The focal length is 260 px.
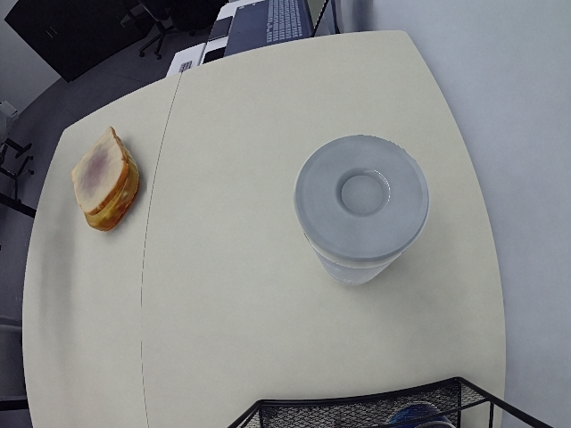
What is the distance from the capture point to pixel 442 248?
225 mm

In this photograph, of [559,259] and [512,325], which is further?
[512,325]

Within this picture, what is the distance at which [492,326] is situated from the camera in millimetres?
185

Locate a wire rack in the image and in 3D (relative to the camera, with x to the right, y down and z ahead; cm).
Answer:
(449, 383), at (15.1, 15.7, 17.4)

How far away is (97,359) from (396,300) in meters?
0.390

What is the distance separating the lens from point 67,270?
0.327m

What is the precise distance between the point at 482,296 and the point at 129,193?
0.434m

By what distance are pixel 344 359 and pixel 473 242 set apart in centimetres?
17.1

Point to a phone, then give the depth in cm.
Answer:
[224, 23], 75.6 cm

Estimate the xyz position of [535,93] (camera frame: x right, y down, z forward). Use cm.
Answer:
(19.3, -9.3, 12.1)

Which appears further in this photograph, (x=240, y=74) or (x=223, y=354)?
(x=240, y=74)

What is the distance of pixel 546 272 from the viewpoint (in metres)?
0.132

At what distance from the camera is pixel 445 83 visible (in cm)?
27.9

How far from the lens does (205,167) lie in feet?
1.048

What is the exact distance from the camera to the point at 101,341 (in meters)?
0.271

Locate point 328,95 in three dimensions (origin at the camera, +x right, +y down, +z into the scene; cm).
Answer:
(5.7, -15.4, 31.6)

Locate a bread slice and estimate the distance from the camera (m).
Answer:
[97, 168], 0.322 m

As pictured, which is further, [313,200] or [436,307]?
[436,307]

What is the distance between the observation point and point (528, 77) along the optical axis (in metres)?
0.123

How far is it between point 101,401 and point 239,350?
0.829 feet
